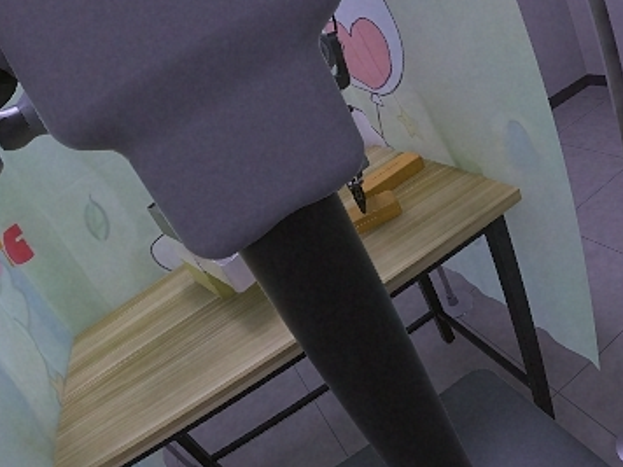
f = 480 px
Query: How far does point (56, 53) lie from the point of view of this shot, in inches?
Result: Roughly 12.8 in
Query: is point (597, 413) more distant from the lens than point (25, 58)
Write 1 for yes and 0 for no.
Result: 1
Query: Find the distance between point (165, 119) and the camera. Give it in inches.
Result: Roughly 15.4 in
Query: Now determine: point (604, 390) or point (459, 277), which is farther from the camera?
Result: Point (459, 277)
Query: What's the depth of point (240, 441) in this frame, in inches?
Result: Roughly 56.2 in
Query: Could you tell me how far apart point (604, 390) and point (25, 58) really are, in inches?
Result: Roughly 56.4 in
